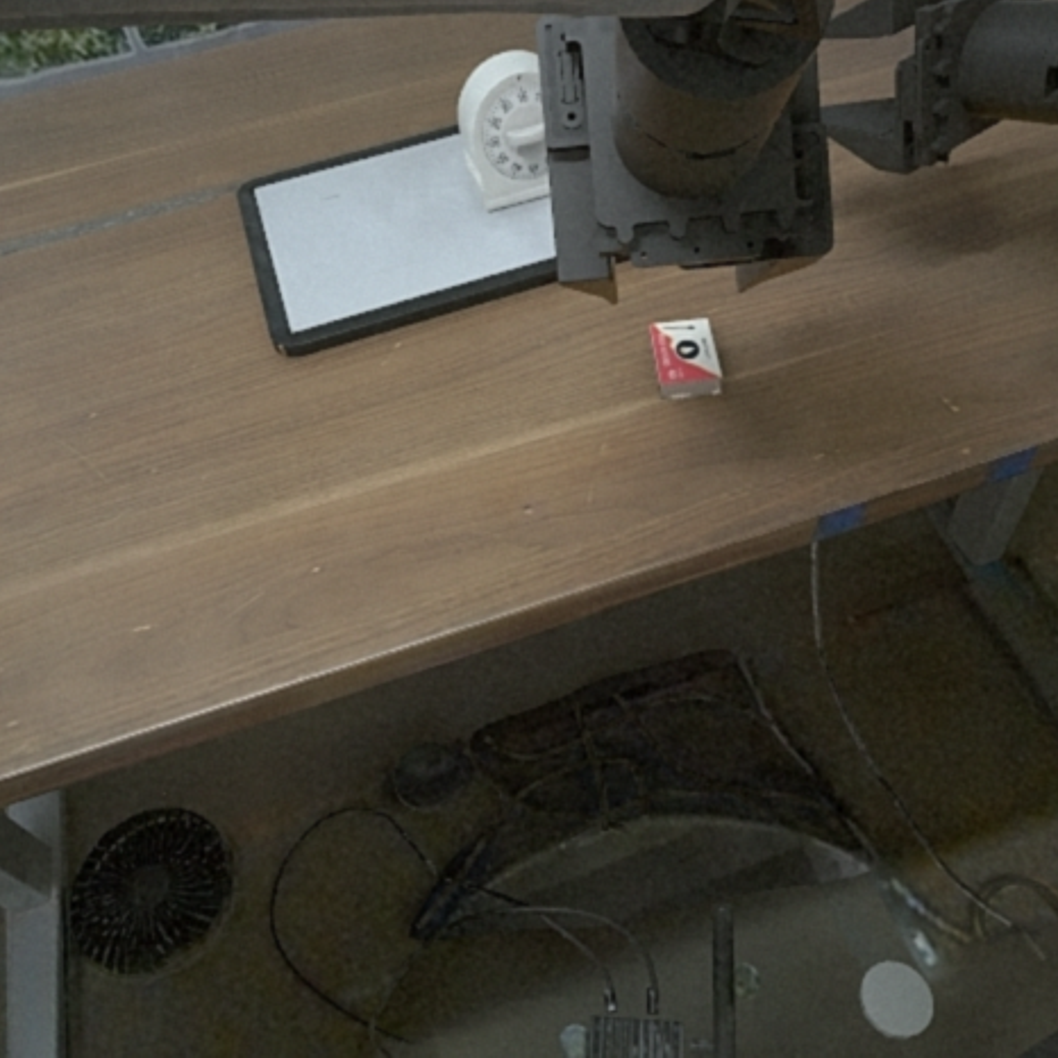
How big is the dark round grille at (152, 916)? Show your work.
Physical size ≈ 21.2 cm
Endpoints: (152, 808), (152, 980)
Apparent size = 980 − 808 = 172 px
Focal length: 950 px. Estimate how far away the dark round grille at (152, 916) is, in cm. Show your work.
Distance = focal length × physical size / apparent size = 950 × 21.2 / 172 = 117.1 cm
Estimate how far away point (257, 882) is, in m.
1.28
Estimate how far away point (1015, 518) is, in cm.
136.6
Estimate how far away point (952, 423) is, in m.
0.52
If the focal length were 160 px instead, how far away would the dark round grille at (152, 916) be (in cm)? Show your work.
Distance = focal length × physical size / apparent size = 160 × 21.2 / 172 = 19.7 cm
